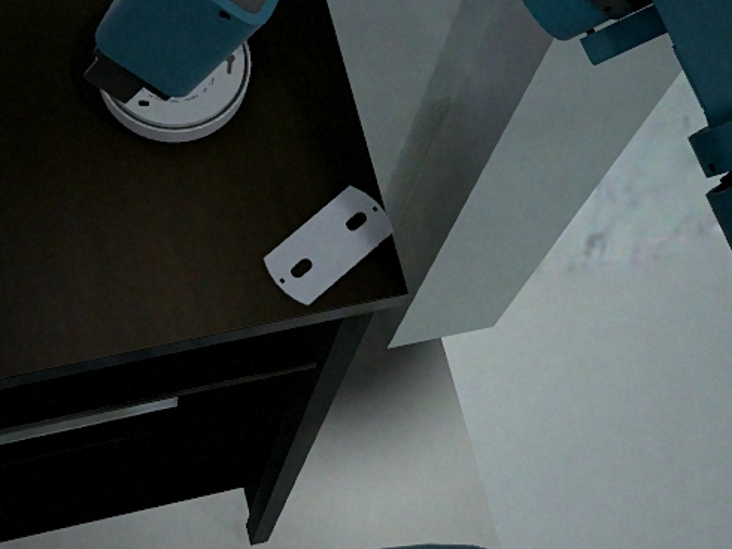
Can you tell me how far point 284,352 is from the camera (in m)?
1.248

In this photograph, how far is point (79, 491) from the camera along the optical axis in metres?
1.778

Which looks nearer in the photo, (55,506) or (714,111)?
(714,111)

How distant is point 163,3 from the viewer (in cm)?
56.9

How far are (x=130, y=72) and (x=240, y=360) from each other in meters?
0.626

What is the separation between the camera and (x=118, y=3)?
595 millimetres

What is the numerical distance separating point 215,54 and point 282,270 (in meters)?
0.417

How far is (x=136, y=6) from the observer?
1.902ft

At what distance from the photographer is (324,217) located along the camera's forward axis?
1.012 m

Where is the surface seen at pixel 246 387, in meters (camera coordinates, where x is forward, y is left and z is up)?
(1.440, 0.112, -0.106)

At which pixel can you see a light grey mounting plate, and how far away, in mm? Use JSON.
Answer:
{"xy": [321, 234], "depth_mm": 1008}

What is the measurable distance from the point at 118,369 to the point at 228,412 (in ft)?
0.733

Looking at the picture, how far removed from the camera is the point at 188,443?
1.813 meters

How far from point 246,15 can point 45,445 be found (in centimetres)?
90.9

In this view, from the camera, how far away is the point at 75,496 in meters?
1.776

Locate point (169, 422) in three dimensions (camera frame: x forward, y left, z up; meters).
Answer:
(1.419, 0.183, -0.138)

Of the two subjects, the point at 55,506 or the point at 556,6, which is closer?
the point at 556,6
